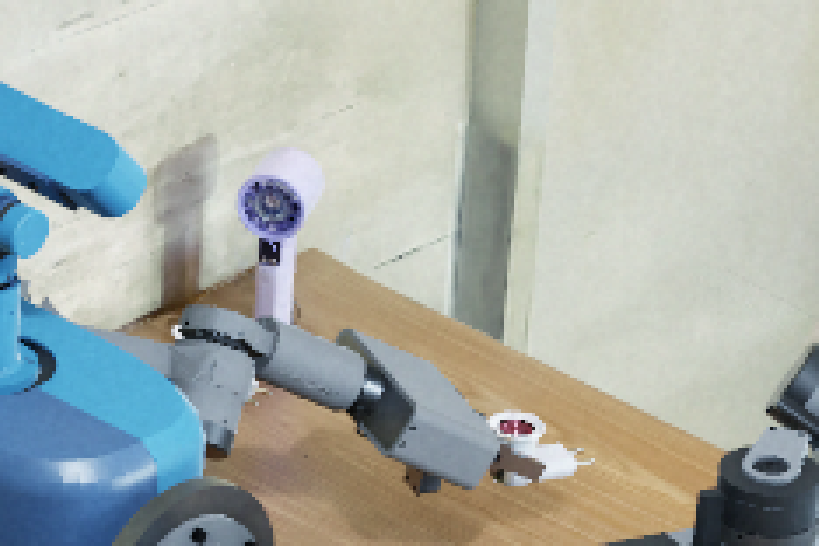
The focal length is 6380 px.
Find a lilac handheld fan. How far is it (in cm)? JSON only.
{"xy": [260, 194], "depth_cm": 500.4}
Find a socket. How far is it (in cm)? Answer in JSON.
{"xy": [523, 435], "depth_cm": 478.2}
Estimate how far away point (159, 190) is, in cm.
506.5
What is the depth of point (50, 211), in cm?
497.6
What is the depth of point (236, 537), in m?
4.093
